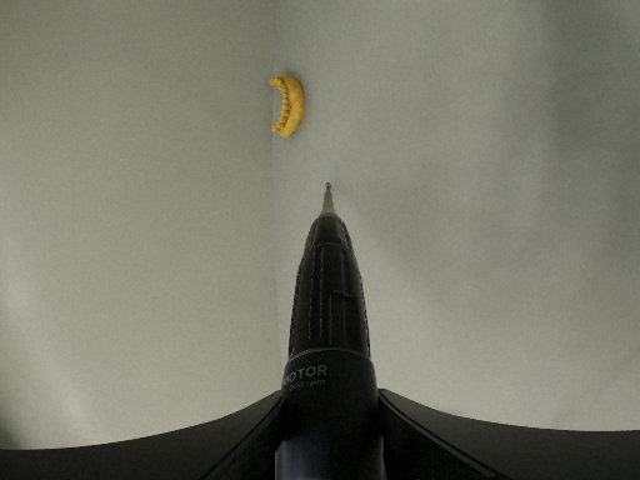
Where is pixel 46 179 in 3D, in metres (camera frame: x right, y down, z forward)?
(-0.236, -0.052, 0.155)

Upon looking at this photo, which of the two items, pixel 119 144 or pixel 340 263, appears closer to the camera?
pixel 340 263

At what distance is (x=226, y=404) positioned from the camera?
347 millimetres

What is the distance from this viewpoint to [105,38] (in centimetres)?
14.8

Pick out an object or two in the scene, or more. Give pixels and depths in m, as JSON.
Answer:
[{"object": "black rotary handpiece", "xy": [329, 351], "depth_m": 0.068}, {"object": "yellow dental model", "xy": [286, 85], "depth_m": 0.226}]

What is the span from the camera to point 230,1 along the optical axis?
204mm

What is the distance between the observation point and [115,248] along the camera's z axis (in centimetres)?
21.4

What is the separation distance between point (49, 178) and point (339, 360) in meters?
0.269

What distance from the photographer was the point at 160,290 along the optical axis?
0.833 ft

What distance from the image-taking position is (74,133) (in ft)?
0.531

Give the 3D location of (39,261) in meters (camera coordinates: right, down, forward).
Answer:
(-0.258, 0.020, 0.164)

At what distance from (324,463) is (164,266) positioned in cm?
26.1

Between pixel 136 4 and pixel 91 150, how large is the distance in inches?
5.68

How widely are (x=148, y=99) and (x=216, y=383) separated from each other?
1.136 ft

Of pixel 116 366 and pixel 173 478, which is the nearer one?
pixel 173 478

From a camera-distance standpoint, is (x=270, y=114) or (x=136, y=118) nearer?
(x=136, y=118)

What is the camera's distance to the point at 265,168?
294 millimetres

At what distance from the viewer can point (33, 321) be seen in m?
0.164
